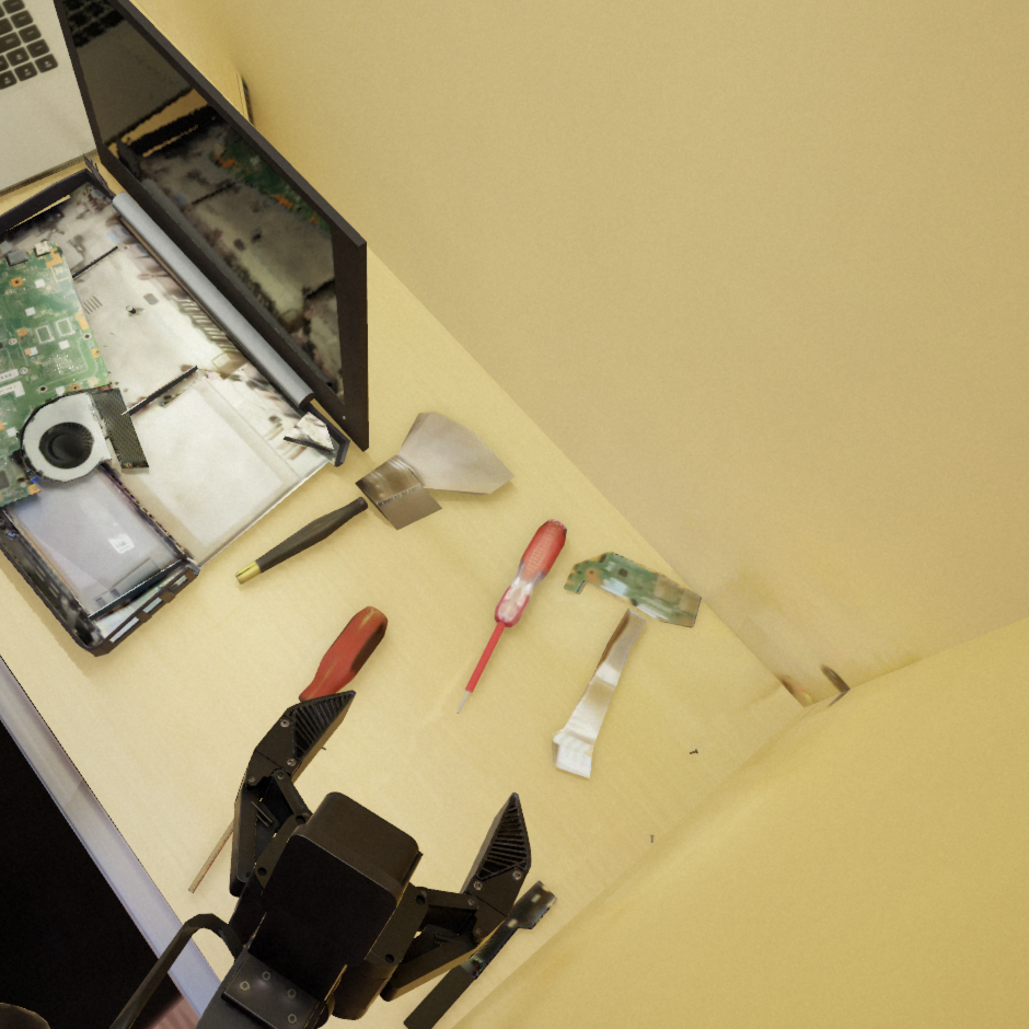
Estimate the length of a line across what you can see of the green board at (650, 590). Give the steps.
Physical span ≈ 9.7 cm
Opposite edges: (573, 565), (698, 607)
Span in the image = √((698 - 573)² + (607 - 565)²) = 132 px
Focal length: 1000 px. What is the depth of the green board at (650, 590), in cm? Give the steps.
Depth = focal length · physical span / span in the image = 1000 · 9.7 / 132 = 73.5 cm
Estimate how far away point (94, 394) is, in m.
0.773
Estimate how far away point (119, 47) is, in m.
0.662
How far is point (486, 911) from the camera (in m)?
0.495
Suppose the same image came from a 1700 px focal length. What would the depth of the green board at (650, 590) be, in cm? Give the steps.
Depth = focal length · physical span / span in the image = 1700 · 9.7 / 132 = 124.9 cm
